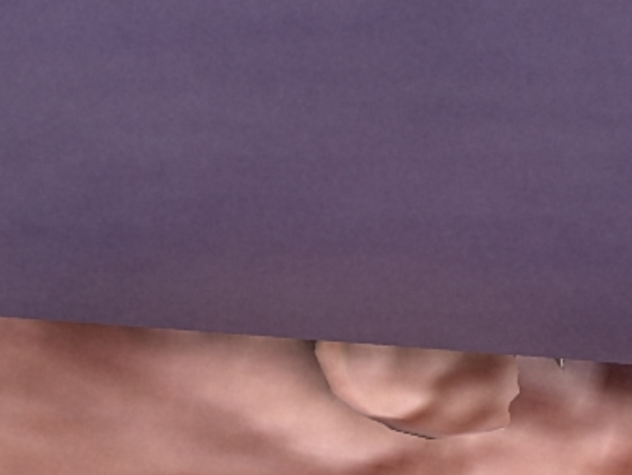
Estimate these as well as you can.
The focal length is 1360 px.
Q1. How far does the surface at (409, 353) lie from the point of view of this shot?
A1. The range from the camera to the surface at (409, 353) is 133 mm.

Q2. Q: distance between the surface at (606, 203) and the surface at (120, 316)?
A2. A string stretched from the surface at (606, 203) to the surface at (120, 316) would measure 39 mm.

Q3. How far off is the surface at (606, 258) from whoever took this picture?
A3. Along the camera's viewing axis, the surface at (606, 258) is 106 mm out.

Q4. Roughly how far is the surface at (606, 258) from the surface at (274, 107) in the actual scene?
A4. The real-world distance between the surface at (606, 258) and the surface at (274, 107) is approximately 29 mm.

